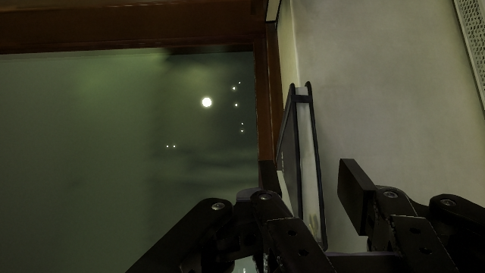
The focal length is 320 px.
How far do I need to slide sideways to line up with the spot at pixel [208, 0]? [cm]
Left: 8.6 cm

How far do I need to slide sideways to line up with the spot at pixel [402, 123]? [cm]
Right: 13.0 cm

How far do I need to slide sideways to line up with the spot at pixel [333, 173]? [cm]
Right: 5.7 cm

how far in front of the tool tip is the large dark notebook at [303, 140], along the approach
[cm]
9.3 cm

How far must the end effector move forward until its tips are level with the spot at pixel [333, 173]? [cm]
13.6 cm

Guess how far the spot at pixel [208, 0] is from the lens. [cm]
51.0 cm

Is the spot at pixel [402, 123] beyond where the jaws end up after a 40 cm advance along their pointing direction? Return a boolean.
False

